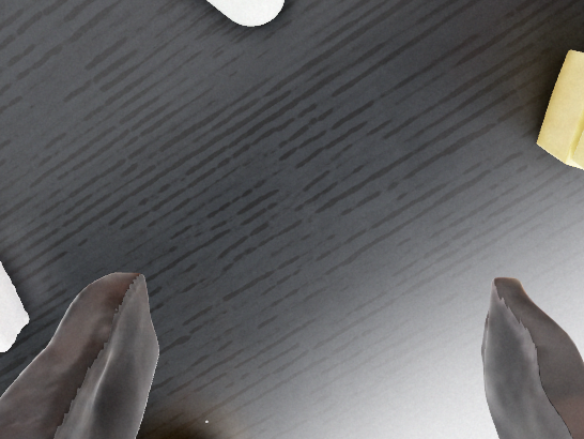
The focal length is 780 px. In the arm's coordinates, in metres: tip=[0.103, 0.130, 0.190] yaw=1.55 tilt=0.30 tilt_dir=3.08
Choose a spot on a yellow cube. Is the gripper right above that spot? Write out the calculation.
Yellow cube: at (579, 92)
Where the gripper would land: (318, 154)
Gap right in the picture ≈ 0.083 m
Gap up in the picture ≈ 0.025 m
Picture right, in the arm's axes = (cos(yaw), sin(yaw)) = (cos(1.55), sin(1.55)) = (0.021, 1.000)
Picture up, in the arm's axes = (-sin(yaw), cos(yaw)) = (-1.000, 0.021)
Move = gap right · picture right + gap up · picture up = 0.083 · (0.021, 1.000) + 0.025 · (-1.000, 0.021) = (-0.023, 0.084) m
Goal = tip + move = (0.103, 0.130) + (-0.023, 0.084) = (0.080, 0.214) m
Distance to move = √((-0.023)² + 0.084²) = 0.087 m
Lined up (within 0.02 m)? 0.087 ≥ 0.02, so no
